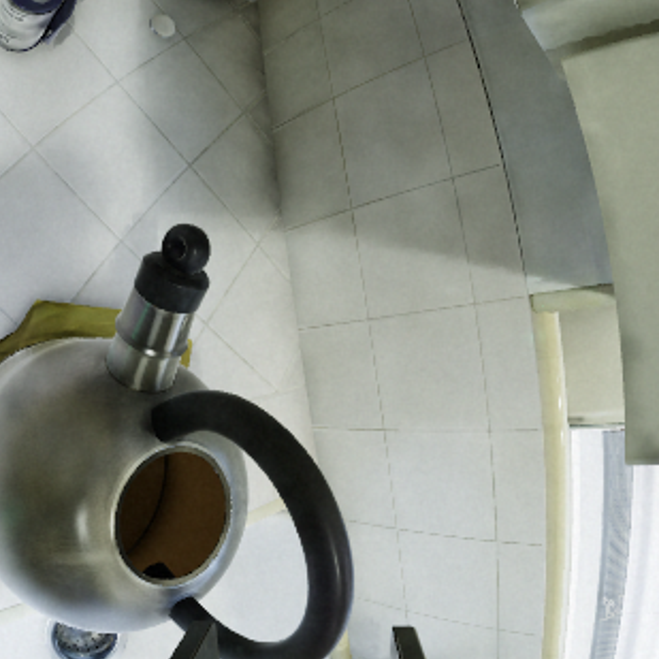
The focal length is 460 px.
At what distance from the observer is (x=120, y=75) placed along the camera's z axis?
0.351 metres

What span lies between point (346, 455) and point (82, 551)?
334mm

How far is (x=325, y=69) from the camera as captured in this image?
0.443 m

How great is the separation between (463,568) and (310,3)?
0.632 m

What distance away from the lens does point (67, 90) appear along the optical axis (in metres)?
0.311

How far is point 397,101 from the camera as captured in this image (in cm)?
39.5

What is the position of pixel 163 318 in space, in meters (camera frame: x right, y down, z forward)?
(-0.077, -0.005, 0.205)

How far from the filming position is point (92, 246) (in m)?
0.331

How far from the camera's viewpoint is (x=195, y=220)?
1.349 feet

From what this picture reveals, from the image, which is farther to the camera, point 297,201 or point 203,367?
point 297,201

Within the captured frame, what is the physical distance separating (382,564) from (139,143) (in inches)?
19.25

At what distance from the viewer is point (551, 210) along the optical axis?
32.4 cm

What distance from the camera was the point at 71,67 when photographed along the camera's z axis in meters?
0.313

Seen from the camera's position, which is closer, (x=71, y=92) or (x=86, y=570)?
(x=86, y=570)

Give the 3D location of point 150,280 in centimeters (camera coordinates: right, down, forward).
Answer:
(-8.0, -2.2, 19.7)

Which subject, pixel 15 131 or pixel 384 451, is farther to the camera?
pixel 384 451

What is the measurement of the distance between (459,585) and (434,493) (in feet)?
0.345
